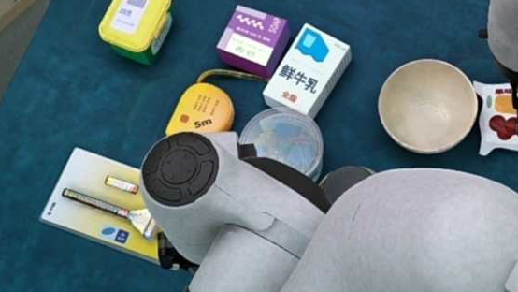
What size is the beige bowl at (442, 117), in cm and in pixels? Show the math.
True span ≈ 11.8 cm
Edges: (378, 106), (477, 106)
Span in pixels = 477 - 378 = 99 px
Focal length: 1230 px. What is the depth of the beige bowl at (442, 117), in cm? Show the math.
Distance from the camera = focal length * true span / span in pixels = 1230 * 11.8 / 99 = 146.6 cm
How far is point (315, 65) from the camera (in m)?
1.513
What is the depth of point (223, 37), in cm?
153.0
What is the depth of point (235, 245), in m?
1.053
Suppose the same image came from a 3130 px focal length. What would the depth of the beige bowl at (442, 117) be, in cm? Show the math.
Distance from the camera = focal length * true span / span in pixels = 3130 * 11.8 / 99 = 373.1 cm
